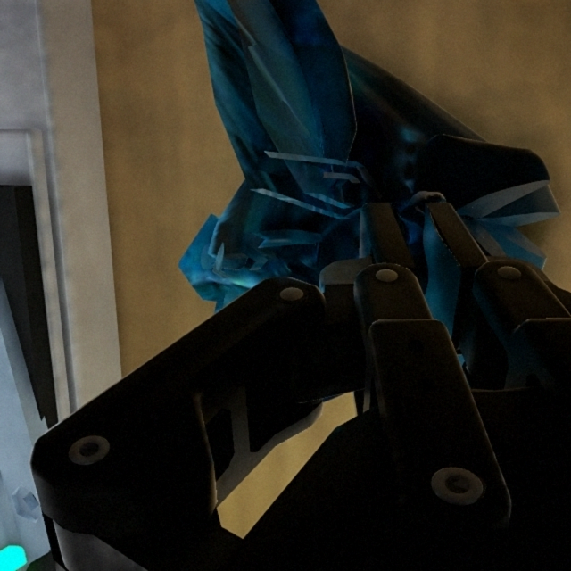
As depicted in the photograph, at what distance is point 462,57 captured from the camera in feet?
0.75

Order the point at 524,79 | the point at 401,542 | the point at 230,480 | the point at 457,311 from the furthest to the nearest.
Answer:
1. the point at 524,79
2. the point at 457,311
3. the point at 230,480
4. the point at 401,542

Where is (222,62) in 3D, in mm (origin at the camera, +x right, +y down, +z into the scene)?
(-15, -52, 156)

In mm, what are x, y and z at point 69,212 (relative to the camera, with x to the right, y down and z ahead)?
(-90, -30, 279)

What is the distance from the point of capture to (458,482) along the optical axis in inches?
2.88

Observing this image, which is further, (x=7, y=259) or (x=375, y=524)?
(x=7, y=259)

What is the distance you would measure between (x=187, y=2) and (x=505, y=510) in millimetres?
244

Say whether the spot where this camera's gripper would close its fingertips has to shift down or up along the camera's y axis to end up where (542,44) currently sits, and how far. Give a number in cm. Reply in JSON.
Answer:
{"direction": "up", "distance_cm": 6.7}

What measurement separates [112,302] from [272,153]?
0.18 metres

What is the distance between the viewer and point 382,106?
191 mm

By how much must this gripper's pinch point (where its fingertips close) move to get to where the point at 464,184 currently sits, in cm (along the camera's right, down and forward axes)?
(1.7, -1.5, 0.5)

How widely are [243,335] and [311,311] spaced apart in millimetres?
14

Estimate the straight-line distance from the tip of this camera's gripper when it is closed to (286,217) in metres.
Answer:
0.03

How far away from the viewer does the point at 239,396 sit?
10.7 cm

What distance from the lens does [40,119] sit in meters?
0.27

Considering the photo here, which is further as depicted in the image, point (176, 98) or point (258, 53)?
point (176, 98)

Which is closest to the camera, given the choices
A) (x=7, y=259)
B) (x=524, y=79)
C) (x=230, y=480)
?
(x=230, y=480)

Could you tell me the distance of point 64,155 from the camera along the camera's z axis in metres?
0.27

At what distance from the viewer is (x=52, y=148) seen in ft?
0.88

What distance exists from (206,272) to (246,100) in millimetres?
74

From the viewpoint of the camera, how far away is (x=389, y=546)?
0.241 ft

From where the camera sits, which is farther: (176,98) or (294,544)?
(176,98)

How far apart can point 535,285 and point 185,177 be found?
7.47 inches

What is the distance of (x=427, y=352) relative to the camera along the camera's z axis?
9.5 centimetres

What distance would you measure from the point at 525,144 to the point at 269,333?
154 millimetres

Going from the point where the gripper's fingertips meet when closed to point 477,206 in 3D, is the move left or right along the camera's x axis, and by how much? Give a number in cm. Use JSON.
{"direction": "right", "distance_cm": 2.1}

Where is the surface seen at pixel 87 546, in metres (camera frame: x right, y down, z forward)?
(-0.025, 0.033, 0.085)
